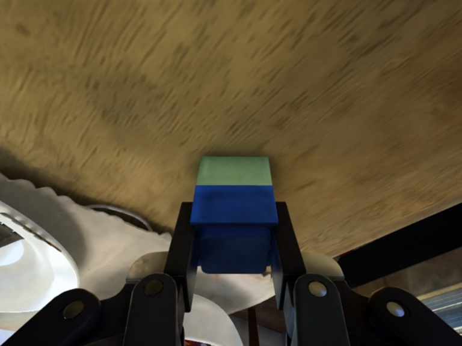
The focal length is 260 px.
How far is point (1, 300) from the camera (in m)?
0.194
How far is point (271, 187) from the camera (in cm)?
10.9
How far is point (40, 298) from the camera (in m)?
0.189
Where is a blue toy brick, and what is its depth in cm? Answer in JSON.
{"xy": [222, 247], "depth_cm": 9.8}
